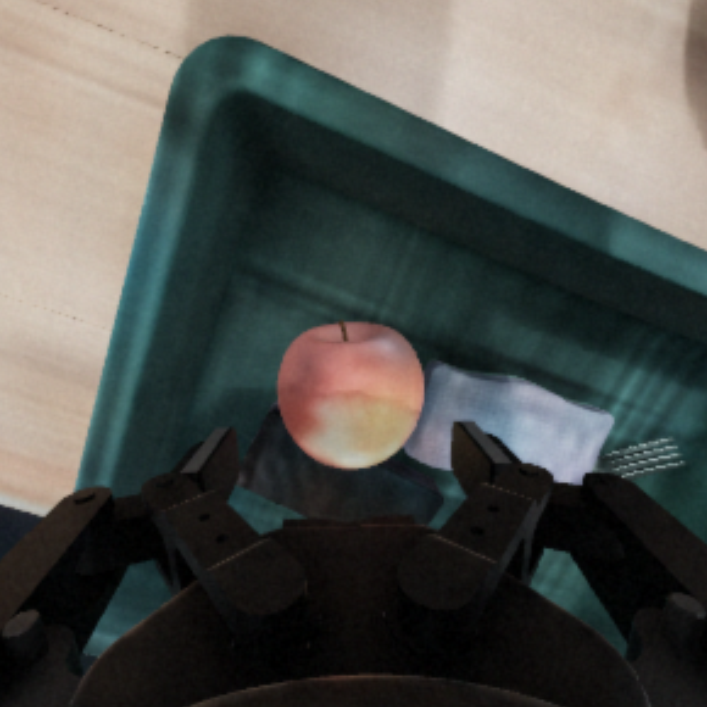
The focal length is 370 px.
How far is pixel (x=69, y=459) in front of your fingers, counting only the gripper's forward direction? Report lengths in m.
0.081 meters

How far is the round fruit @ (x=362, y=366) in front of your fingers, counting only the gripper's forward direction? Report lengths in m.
0.012 meters

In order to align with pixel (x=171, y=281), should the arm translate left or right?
Left

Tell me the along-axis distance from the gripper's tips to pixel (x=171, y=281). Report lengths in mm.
9 millimeters

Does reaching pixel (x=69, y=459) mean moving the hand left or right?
Left

